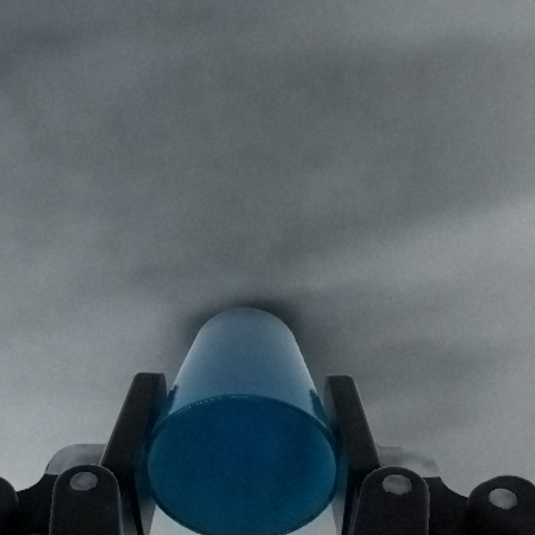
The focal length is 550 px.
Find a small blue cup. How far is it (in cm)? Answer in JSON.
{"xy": [235, 427], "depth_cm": 14.6}
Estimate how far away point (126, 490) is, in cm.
9.3
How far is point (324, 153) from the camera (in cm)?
13.9
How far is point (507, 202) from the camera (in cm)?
14.3
